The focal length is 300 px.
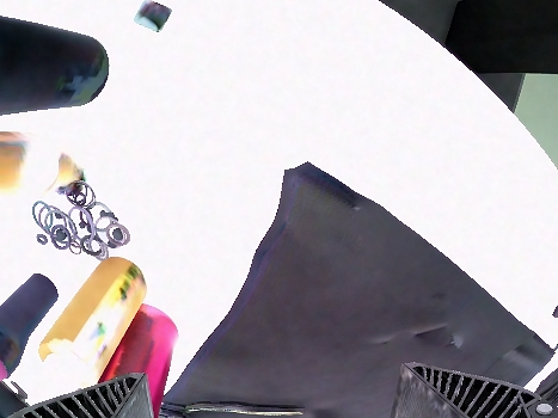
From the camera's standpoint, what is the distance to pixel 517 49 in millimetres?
421

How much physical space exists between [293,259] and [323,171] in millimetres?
74

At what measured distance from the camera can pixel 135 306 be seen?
0.671ft

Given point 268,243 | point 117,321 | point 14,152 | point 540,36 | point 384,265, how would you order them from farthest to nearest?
1. point 540,36
2. point 384,265
3. point 268,243
4. point 117,321
5. point 14,152

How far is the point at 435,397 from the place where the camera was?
61 millimetres

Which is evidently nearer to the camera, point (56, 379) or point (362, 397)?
point (56, 379)

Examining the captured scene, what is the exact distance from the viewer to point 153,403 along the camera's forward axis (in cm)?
17.2

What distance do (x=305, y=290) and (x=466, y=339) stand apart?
0.253 metres

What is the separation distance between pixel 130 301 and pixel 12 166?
130 millimetres

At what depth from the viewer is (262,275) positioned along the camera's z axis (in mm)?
240

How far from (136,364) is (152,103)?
183 millimetres

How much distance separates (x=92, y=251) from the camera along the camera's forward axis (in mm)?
220

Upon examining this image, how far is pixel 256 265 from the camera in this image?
236 mm

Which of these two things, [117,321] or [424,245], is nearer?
[117,321]

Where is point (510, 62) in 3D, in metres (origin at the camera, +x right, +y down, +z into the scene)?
(0.549, -0.321, 0.488)

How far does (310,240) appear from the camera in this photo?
0.233m

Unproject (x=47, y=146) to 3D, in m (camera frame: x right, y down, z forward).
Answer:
(-0.136, -0.036, 0.135)
